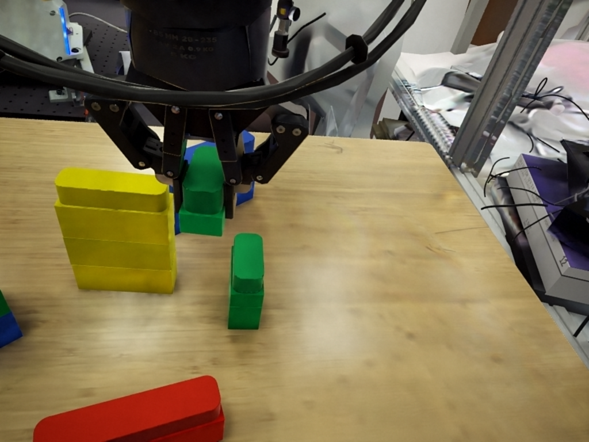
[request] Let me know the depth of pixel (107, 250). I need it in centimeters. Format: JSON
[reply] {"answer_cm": 40.1}
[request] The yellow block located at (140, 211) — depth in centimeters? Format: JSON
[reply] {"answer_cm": 37.3}
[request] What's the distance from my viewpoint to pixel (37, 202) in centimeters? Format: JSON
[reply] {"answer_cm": 52.1}
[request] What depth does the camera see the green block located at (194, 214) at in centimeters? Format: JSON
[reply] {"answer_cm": 30.4}
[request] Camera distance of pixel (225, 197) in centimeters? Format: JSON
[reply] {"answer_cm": 30.8}
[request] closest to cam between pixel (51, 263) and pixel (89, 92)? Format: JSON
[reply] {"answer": "pixel (89, 92)"}
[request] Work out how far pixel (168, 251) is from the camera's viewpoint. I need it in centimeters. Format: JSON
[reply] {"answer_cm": 40.6}
